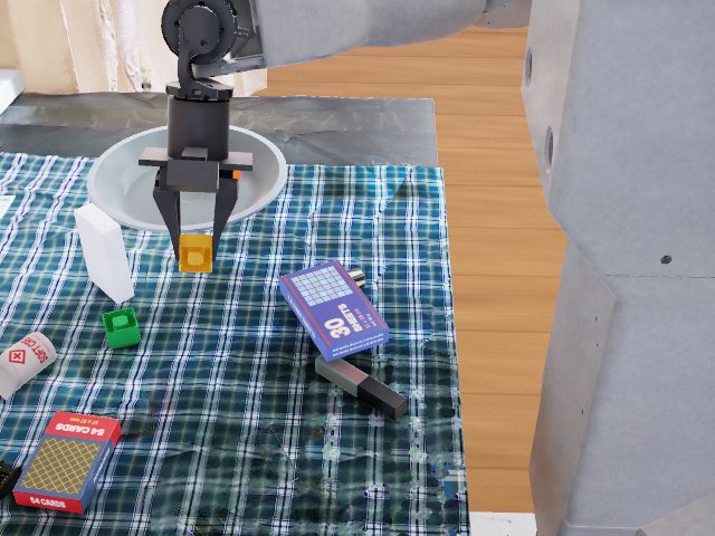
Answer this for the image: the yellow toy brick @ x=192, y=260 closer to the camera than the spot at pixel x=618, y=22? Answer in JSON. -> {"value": false}
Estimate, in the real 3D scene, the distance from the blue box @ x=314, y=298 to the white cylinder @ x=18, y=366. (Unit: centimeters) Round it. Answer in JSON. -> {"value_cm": 28}
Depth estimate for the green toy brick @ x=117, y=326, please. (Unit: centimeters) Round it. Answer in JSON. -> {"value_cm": 93}
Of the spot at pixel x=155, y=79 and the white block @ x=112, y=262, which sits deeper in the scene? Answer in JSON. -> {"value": "spot at pixel x=155, y=79"}
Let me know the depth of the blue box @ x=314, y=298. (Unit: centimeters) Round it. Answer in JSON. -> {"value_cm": 94}
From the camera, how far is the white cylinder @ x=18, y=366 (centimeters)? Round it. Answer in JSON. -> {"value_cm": 88}
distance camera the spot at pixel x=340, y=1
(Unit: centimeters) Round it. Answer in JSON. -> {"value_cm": 89}
